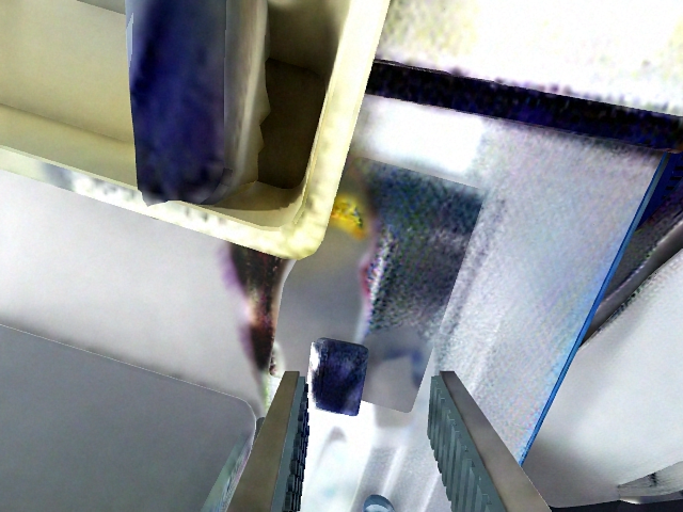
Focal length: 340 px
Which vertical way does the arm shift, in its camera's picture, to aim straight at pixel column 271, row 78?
up
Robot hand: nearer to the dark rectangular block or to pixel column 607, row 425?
dark rectangular block
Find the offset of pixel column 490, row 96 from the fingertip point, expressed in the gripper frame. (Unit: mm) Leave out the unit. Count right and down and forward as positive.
52, -103, 58
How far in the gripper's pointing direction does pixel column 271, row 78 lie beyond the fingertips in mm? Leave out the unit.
64
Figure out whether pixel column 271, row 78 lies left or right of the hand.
left
